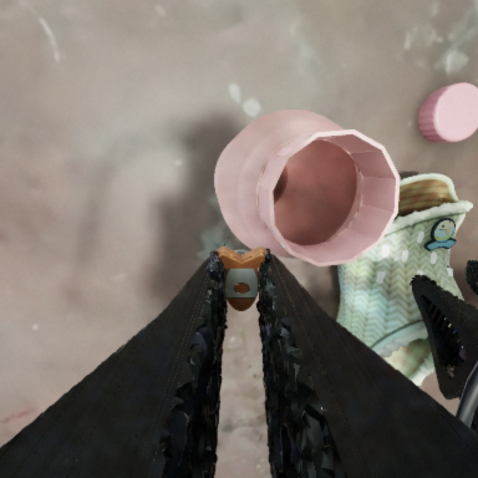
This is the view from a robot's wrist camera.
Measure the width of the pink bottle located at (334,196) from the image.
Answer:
83 mm.
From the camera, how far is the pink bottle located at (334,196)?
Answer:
183 mm.
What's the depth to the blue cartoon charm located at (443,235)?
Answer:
256 mm.
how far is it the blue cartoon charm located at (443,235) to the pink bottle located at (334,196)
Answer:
144 mm.
